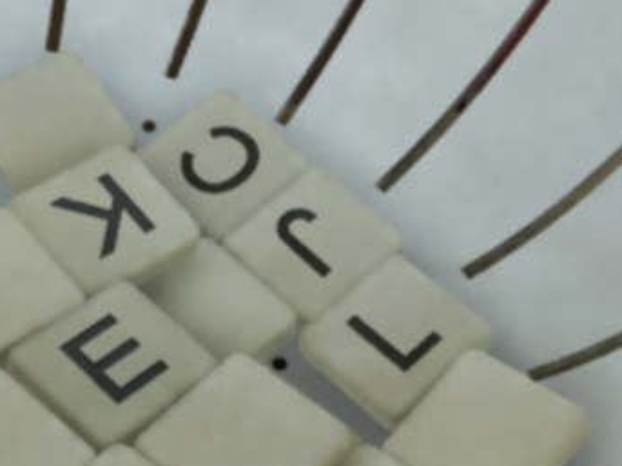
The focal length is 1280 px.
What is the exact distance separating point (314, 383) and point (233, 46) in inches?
2.20

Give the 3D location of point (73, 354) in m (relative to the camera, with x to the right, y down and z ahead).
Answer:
(-0.029, 0.015, 0.157)

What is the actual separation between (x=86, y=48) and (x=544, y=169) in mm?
71

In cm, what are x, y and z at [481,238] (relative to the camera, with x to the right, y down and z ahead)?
(2.4, 0.1, 17.8)

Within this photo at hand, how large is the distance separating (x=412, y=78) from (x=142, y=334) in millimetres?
58

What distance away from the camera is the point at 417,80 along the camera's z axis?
189 millimetres

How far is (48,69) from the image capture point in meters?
0.19

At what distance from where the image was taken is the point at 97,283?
0.17 m

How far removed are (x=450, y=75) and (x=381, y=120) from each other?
0.040 ft

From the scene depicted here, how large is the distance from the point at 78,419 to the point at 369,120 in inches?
2.55

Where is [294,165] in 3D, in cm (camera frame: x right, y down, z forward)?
(-0.2, -1.0, 18.2)

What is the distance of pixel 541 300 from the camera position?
6.76 inches

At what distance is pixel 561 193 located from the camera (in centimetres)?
17.6

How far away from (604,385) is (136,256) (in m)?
0.06

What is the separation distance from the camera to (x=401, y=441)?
156 mm

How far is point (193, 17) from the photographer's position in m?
1.49

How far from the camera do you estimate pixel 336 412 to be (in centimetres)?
16.6

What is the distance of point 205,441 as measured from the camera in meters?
0.15
